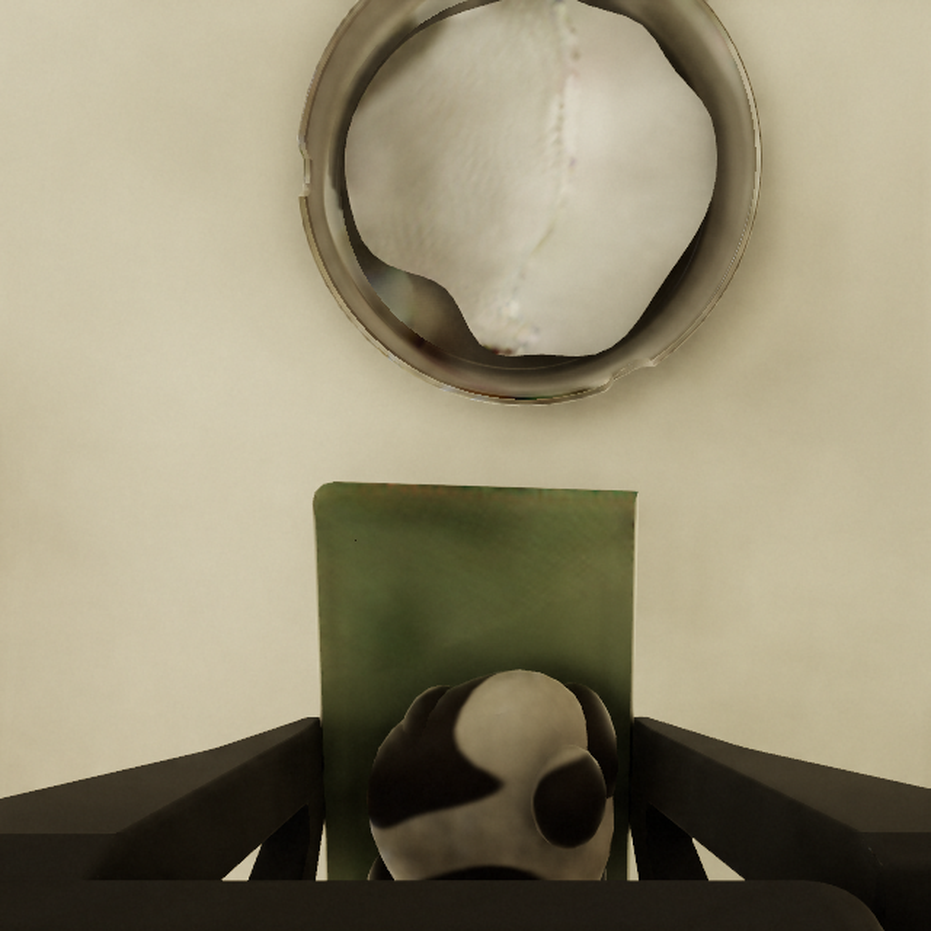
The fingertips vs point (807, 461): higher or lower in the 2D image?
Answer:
Lower.
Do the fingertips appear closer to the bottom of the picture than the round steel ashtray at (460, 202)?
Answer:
Yes.
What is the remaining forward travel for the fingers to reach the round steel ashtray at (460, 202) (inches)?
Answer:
2.6 inches.
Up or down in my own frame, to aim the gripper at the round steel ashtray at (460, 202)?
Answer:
Up.
